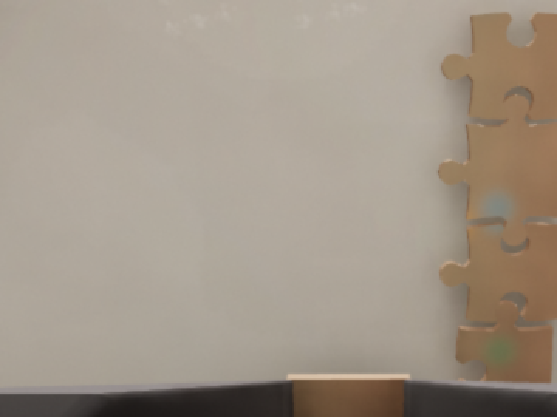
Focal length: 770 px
Camera distance of point (502, 207) (meters)? Number only.
Answer: 0.14
does point (551, 84) exceed 0.07 m in distance from the camera
Yes or no?
Answer: yes
How much distance separates the camera from point (531, 332) (meters)? Number only.
Answer: 0.14
